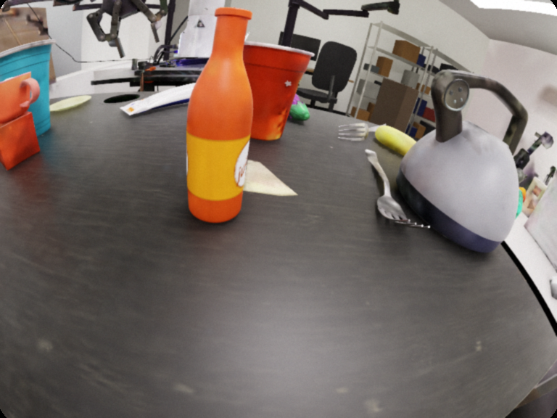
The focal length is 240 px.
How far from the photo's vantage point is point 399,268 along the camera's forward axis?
0.422ft

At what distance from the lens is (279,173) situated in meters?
0.193

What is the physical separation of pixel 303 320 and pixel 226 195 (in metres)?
0.072

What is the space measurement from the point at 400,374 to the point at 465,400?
0.045 m

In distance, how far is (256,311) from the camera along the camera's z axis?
94mm

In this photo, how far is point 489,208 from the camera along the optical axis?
0.131 m

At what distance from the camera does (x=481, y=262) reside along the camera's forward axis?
0.147m

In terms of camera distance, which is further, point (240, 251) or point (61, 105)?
point (61, 105)

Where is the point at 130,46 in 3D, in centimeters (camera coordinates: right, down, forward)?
(-131.7, -145.3, 146.4)

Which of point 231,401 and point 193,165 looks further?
point 193,165

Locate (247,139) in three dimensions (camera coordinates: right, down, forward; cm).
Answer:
(-1.5, -3.4, 11.1)

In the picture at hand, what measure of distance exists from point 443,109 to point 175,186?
0.212 meters

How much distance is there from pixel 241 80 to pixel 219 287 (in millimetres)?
92

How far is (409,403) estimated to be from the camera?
0.064m

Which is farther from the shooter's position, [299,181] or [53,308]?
[299,181]

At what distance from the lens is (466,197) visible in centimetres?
14.0

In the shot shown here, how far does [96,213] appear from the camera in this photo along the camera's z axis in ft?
0.382

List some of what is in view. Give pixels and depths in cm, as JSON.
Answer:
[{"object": "yellow banana", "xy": [404, 140], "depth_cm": 29.6}, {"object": "white tube", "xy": [180, 93], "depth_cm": 29.5}, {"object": "orange bottle", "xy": [207, 195], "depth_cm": 11.7}, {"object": "gray kettle", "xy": [450, 186], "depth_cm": 14.8}]
